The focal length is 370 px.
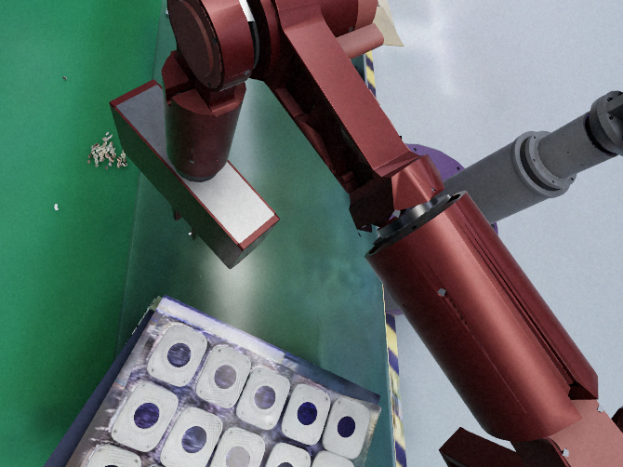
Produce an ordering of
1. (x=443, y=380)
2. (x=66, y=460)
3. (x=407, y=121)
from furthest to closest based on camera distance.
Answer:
(x=407, y=121) → (x=443, y=380) → (x=66, y=460)

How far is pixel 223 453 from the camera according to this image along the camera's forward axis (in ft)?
0.980

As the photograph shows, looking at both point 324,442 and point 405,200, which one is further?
point 324,442

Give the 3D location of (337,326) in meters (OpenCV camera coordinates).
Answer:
(0.035, 0.129, 0.519)

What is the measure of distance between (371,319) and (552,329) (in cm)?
38.4

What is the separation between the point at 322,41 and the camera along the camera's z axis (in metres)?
0.179

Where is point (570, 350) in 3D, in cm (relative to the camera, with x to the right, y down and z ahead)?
(11.3, 5.1, 16.6)

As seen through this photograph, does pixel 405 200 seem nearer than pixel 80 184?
Yes

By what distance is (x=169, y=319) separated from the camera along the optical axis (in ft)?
1.052

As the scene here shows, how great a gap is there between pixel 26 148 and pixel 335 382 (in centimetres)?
45.8

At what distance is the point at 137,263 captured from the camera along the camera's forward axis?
456mm

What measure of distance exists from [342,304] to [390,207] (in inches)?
14.88

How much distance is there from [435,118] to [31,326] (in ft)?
5.863

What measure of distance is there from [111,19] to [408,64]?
1607mm

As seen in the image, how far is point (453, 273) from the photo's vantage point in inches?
6.32

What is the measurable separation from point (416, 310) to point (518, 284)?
0.148ft

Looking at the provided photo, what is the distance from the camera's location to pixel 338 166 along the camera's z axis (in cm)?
19.6

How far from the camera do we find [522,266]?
1713 mm

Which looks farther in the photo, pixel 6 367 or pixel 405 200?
pixel 6 367

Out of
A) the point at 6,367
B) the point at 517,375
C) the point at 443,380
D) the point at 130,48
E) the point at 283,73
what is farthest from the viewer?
the point at 443,380

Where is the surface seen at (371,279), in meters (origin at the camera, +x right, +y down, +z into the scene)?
(0.089, 0.068, 0.557)

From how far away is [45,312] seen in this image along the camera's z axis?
1.358 feet

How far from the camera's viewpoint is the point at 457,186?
977mm
